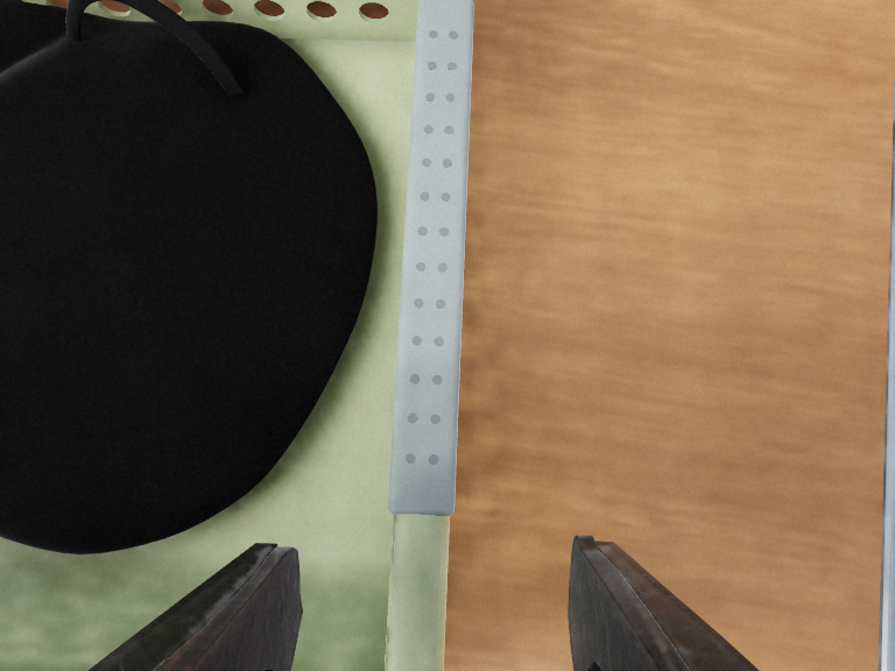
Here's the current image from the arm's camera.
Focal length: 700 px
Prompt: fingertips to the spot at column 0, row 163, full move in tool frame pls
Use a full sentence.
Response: To bring the fingertips to the spot at column 0, row 163, the gripper must move 4.5 in to the left, 1.4 in up and 4.1 in forward.

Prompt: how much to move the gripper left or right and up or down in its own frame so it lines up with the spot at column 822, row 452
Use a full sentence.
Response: The alignment correction needed for the spot at column 822, row 452 in the gripper's frame is 4.1 in to the right and 1.6 in down.

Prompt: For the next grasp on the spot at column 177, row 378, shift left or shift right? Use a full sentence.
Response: To bring the tool in line with the spot at column 177, row 378, nudge it left.

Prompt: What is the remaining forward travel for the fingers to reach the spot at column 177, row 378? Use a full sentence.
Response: The fingertips would draw level with the spot at column 177, row 378 after a forward move of 3.1 in.

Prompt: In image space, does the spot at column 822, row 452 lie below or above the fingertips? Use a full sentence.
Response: The spot at column 822, row 452 appears above the fingertips in the frame.

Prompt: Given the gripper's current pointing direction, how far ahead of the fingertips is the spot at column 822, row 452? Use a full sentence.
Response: Measured along the approach axis, the fingertips are short of the spot at column 822, row 452 by 3.6 in.

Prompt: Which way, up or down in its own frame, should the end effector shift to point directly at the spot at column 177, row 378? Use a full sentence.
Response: For pointing at the spot at column 177, row 378, the required vertical shift in the tool frame is down.

